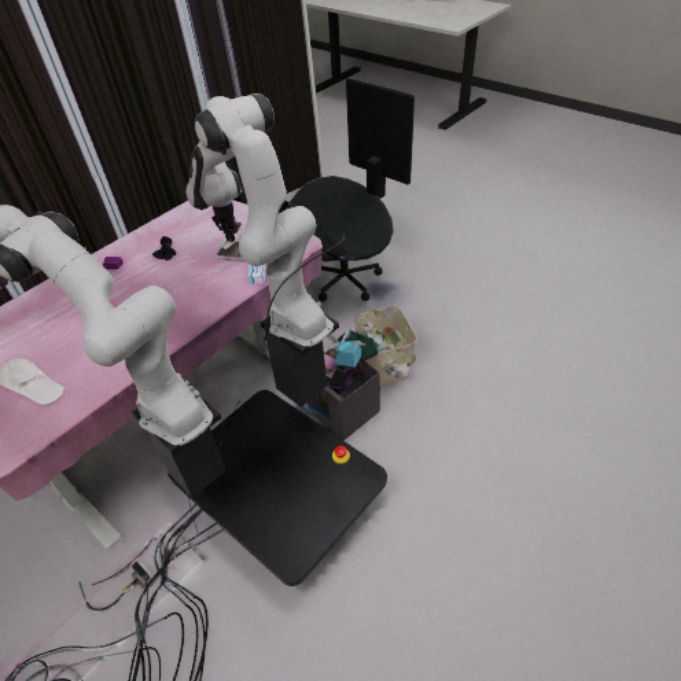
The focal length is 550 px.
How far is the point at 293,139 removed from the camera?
352.2 cm

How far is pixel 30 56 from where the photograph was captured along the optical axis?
2.132 meters

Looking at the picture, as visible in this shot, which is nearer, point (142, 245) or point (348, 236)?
point (142, 245)

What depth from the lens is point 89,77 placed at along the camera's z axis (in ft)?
7.560

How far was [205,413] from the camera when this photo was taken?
5.159ft

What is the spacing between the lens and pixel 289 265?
1.662 m

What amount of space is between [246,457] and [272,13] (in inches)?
94.47

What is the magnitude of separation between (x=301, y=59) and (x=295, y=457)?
2.397m

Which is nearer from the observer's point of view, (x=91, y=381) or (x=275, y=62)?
(x=91, y=381)

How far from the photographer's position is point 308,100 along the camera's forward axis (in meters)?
3.450

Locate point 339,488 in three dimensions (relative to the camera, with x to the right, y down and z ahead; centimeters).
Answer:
(-0.4, 56.2, 207.1)

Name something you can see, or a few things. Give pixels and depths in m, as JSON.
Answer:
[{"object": "white slipper", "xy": [43, 389], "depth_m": 1.695}, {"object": "pink tablecloth", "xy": [40, 310], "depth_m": 1.970}]

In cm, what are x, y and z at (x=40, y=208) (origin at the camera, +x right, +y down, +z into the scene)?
(-129.6, -57.0, 236.3)

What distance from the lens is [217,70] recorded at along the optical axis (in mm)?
2778

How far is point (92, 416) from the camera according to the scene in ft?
5.394

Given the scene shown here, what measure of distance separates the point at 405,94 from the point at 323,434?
1579 millimetres

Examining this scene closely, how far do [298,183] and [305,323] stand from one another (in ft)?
7.377

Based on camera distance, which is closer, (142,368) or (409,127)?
(142,368)
